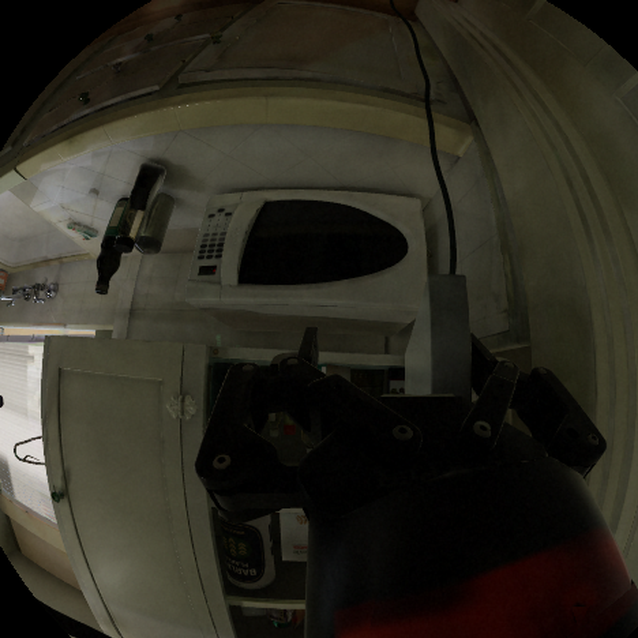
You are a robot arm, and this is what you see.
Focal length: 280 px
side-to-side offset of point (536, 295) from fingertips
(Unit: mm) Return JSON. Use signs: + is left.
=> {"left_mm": -190}
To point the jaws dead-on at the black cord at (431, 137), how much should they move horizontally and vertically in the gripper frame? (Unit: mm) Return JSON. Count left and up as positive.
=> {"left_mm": -96, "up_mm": 192}
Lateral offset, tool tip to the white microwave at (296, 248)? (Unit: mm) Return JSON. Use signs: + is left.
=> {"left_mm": 108}
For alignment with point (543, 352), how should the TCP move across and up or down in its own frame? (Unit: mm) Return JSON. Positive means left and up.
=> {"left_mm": -187, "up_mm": -48}
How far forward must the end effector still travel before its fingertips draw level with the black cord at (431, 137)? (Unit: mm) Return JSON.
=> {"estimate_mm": 235}
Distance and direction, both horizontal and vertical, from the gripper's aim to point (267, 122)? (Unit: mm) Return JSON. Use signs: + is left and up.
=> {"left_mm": 145, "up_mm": 239}
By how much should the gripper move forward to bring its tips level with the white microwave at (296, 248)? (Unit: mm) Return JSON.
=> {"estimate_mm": 342}
